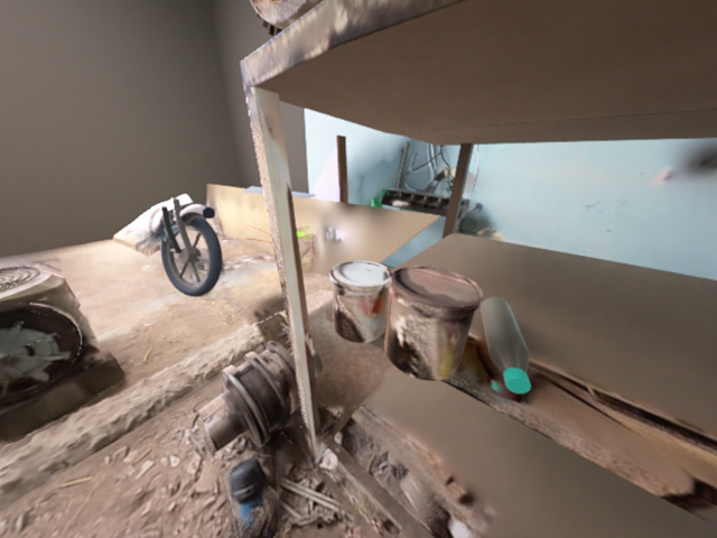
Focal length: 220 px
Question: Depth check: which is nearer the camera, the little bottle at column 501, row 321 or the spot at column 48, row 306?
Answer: the little bottle at column 501, row 321

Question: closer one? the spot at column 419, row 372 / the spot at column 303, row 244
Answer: the spot at column 419, row 372

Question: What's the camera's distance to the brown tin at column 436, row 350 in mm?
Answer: 234 millimeters

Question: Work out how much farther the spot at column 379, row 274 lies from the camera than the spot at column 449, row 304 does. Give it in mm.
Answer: 83 millimeters

